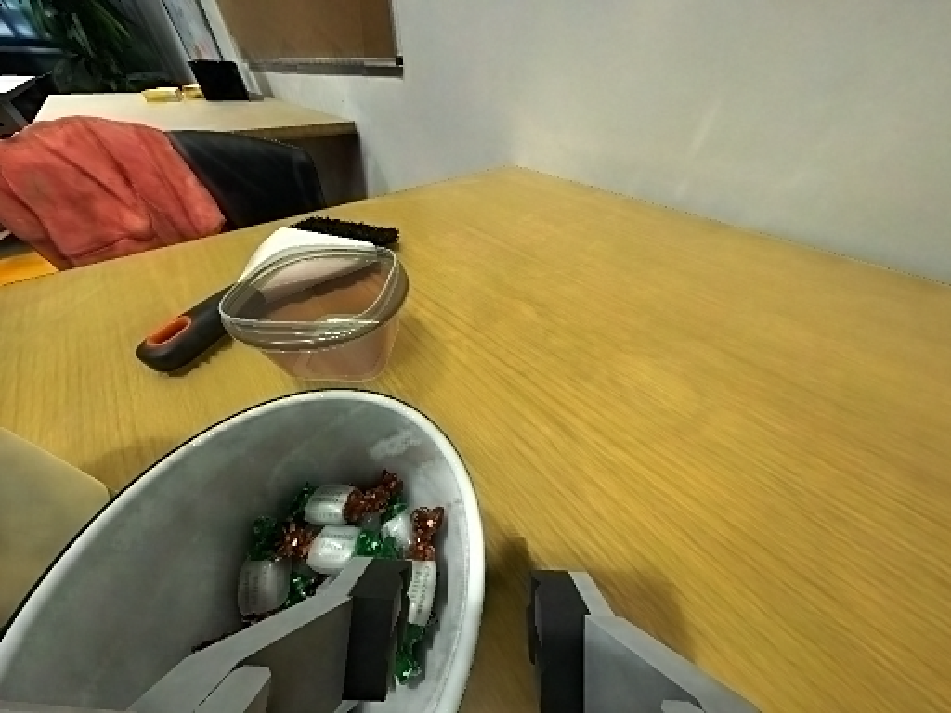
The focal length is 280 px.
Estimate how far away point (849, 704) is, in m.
0.122
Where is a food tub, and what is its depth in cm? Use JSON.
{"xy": [353, 338], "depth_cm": 17.8}
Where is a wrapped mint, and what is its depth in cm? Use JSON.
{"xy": [353, 504], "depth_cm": 14.0}
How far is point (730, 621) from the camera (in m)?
0.139
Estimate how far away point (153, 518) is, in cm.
9.7
